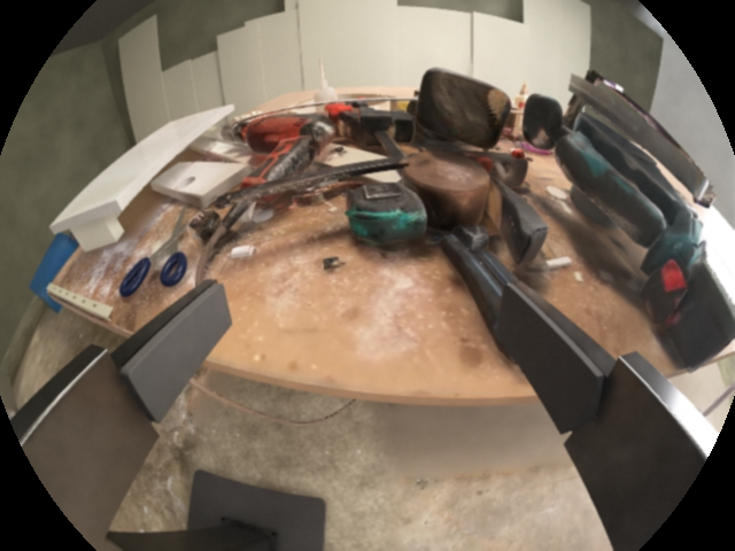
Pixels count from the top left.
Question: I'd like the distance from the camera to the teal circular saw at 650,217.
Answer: 5.3 inches

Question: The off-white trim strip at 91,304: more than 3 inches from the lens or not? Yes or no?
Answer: yes

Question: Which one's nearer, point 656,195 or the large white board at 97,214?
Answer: point 656,195

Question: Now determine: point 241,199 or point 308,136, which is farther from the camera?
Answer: point 308,136

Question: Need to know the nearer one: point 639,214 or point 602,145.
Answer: point 639,214

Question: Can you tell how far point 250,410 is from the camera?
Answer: 8.4 inches

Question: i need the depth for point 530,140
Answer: 9.8 inches

